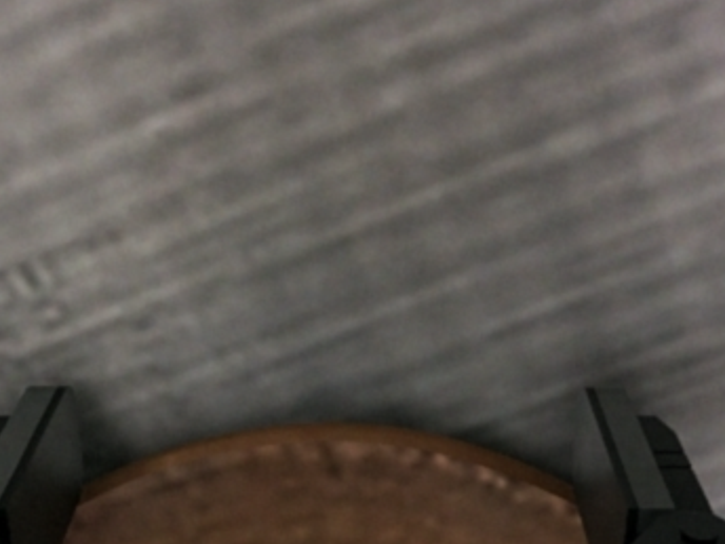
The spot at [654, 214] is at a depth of 7.0 inches.
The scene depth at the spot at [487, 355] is 7.4 inches.
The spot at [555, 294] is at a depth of 7.3 inches.
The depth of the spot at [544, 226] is 7.1 inches.
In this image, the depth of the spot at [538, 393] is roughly 7.6 inches.
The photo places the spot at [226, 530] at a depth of 7.7 inches.
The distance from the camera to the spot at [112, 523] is 7.7 inches.
